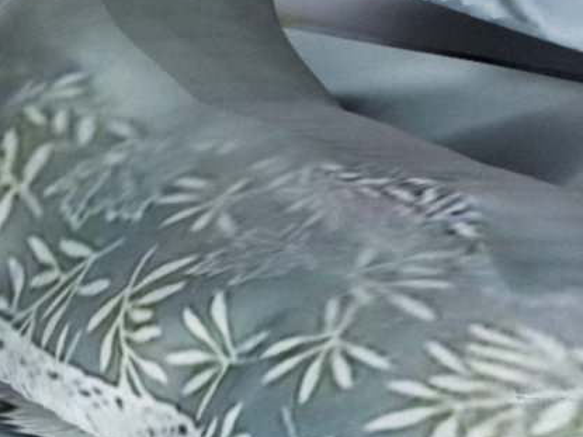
the pillow at pixel column 141, row 233 distance from viewpoint:
758 millimeters
the spot at pixel column 225, row 96 distance from viewpoint:
817 millimeters
the spot at pixel column 392, row 298 distance from viewpoint:
697 millimeters
the spot at pixel column 9, row 194 distance from viewpoint:
788 millimeters
the spot at pixel column 559, row 228 distance from viewpoint:
745 millimeters
the spot at pixel column 110, row 430 distance from viewpoint:
734 millimeters
depth of the spot at pixel column 444, row 28:
1197 millimeters
